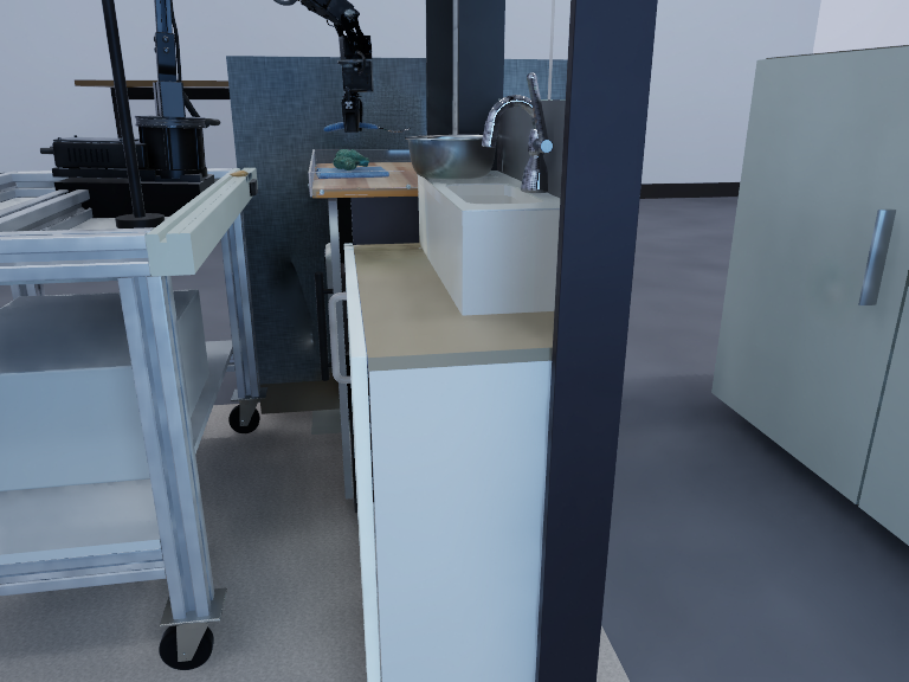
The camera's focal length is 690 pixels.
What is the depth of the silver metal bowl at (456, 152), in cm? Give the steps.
Actual span ≈ 10.3 cm
Opposite edges: (411, 157), (494, 157)
Span in pixels = 494 − 411 = 83 px
Depth = focal length × actual span / span in pixels = 690 × 10.3 / 83 = 85.6 cm
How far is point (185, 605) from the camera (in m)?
0.785
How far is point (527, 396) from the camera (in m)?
0.584
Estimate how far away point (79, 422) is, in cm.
81.8
